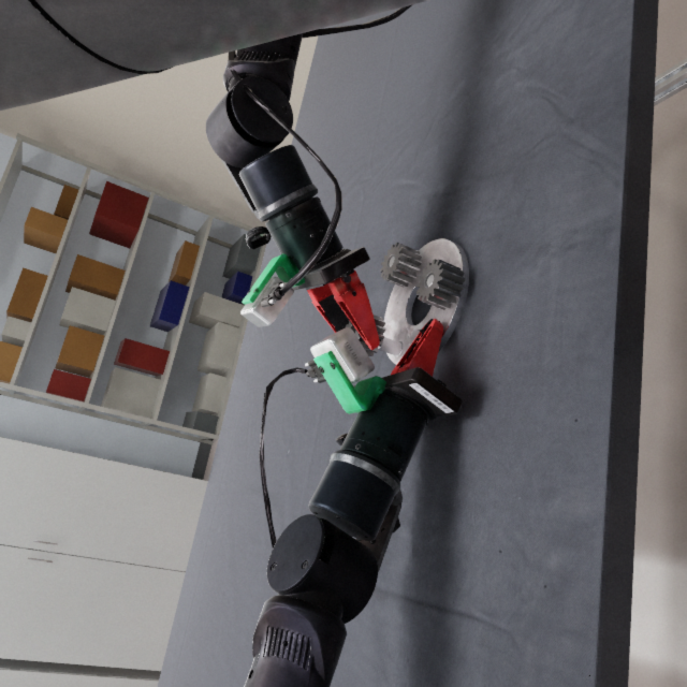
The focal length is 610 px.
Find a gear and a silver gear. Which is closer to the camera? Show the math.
Gear: pixel (449, 283), depth ~ 55.5 cm
Silver gear: pixel (410, 264), depth ~ 64.5 cm
Depths: 55.5 < 64.5
Answer: gear
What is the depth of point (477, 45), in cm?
70.3
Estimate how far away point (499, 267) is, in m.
0.537
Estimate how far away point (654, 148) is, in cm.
166.1
